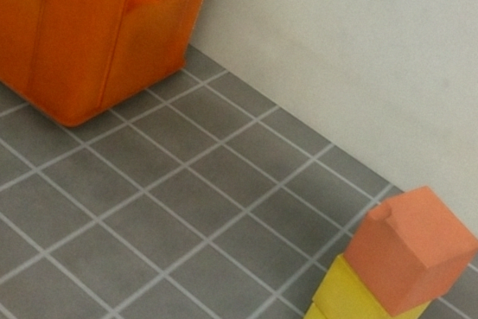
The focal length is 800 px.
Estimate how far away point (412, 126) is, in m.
0.507
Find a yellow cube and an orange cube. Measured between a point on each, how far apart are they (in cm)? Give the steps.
Yellow cube: at (354, 310), depth ≈ 35.6 cm
Orange cube: at (386, 252), depth ≈ 33.4 cm
Gap across the image ≈ 3.1 cm
Depth gap = 35.6 − 33.4 = 2.2 cm
Total distance = √(gap across the image² + depth gap²) = √(3.1² + 2.2²) = 3.8 cm
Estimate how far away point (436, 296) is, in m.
0.351
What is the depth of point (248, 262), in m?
0.437
